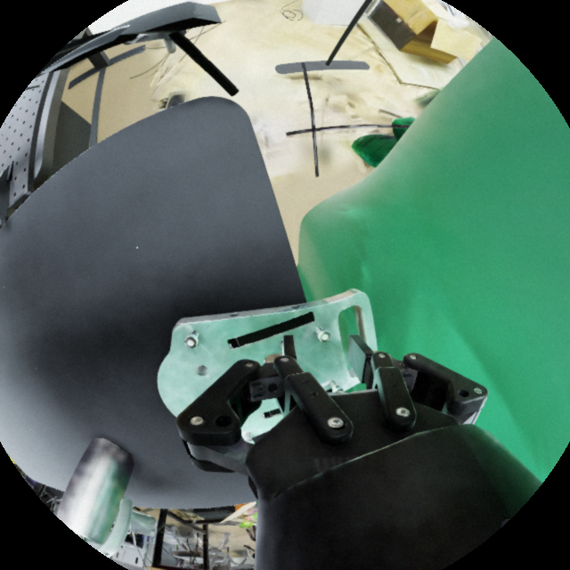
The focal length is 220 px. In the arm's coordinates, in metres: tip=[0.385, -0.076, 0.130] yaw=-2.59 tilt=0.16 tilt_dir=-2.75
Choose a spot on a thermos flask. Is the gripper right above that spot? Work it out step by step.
Thermos flask: pixel (103, 452)
Where the gripper would land: (297, 316)
Gap right in the picture ≈ -0.317 m
Gap up in the picture ≈ -0.238 m
Picture right, in the arm's axes = (cos(yaw), sin(yaw)) = (cos(-2.59), sin(-2.59)) = (-0.852, -0.524)
Picture up, in the arm's axes = (-sin(yaw), cos(yaw)) = (0.524, -0.852)
Move = gap right × picture right + gap up × picture up = -0.317 × (-0.852, -0.524) + (-0.238) × (0.524, -0.852) = (0.145, 0.369) m
New position = tip + move = (0.385, -0.076) + (0.145, 0.369) = (0.530, 0.293) m
Length of the move = √(0.145² + 0.369²) = 0.396 m
Lined up (within 0.02 m)? 0.396 ≥ 0.02, so no
